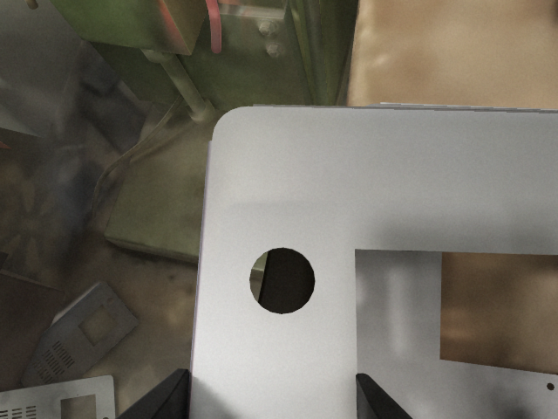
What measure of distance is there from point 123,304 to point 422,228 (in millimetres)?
1030

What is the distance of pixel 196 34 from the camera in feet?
1.997

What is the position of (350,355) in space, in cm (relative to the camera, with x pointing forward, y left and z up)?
(10.5, -1.7, -3.4)

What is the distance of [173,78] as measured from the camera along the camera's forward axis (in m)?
0.756

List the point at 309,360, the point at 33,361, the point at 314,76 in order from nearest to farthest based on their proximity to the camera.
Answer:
the point at 309,360 < the point at 314,76 < the point at 33,361

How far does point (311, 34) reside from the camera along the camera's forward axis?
2.547 ft

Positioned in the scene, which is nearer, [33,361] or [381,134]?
[381,134]

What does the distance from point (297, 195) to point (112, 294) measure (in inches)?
40.72

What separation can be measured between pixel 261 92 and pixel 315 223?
772mm

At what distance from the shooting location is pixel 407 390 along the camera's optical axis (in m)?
0.159

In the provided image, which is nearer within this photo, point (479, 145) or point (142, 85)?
point (479, 145)

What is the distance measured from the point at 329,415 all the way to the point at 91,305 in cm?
106.1

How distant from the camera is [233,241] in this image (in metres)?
0.113

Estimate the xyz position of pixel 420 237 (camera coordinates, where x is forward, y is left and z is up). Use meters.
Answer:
(0.113, -0.036, -0.007)

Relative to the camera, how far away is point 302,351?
0.106 metres

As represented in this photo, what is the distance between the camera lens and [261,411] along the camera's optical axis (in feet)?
0.334

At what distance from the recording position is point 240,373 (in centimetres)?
10.4

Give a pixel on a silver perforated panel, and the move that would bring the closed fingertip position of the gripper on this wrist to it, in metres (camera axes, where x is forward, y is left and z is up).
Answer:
(263, 356), offset (-0.004, 0.002, 0.010)
